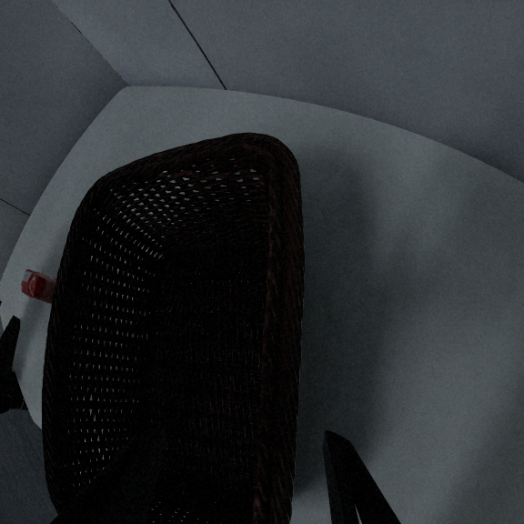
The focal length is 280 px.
Gripper pointing at the point at column 289, row 216 with under 3 centimeters of offset from its axis? Answer in JSON.
Answer:
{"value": false}
left/right distance from the fingertips to the point at column 352, row 366
Use cm. A rough figure will do. Answer in JSON. Positive means right.
Answer:
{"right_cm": 7}
What up/down adjustment of the end effector, in its own frame, centers it on the dark brown woven basket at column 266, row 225, in cm? A rough figure will do. Answer in JSON. Count up as positive.
Answer:
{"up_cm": 6}
